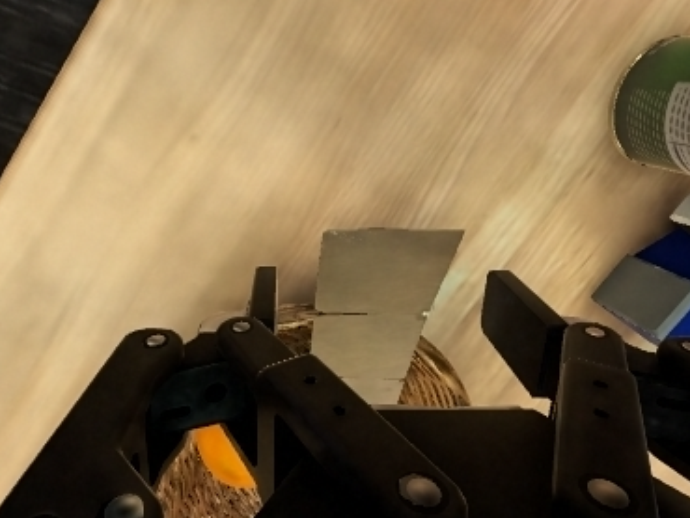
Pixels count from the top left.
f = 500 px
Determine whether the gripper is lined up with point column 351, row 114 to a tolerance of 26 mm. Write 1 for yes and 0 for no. 0
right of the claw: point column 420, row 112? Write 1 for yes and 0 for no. 1
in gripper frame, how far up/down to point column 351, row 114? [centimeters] up by 4.9 cm
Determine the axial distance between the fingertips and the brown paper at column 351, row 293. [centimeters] 0.9 cm
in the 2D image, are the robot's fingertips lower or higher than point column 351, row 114 lower
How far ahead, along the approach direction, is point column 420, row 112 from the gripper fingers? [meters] 0.088 m
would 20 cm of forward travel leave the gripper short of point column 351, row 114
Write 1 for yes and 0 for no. 0
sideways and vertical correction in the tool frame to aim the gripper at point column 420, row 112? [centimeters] right by 3.4 cm, up by 5.0 cm
